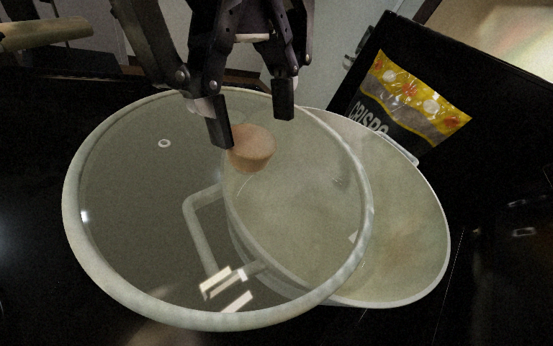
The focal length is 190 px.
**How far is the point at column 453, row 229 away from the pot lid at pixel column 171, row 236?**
39.7 cm.

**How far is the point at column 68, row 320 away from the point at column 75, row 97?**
32.1 cm.

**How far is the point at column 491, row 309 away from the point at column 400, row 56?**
48.9 cm.

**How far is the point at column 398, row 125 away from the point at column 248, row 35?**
36.7 cm.

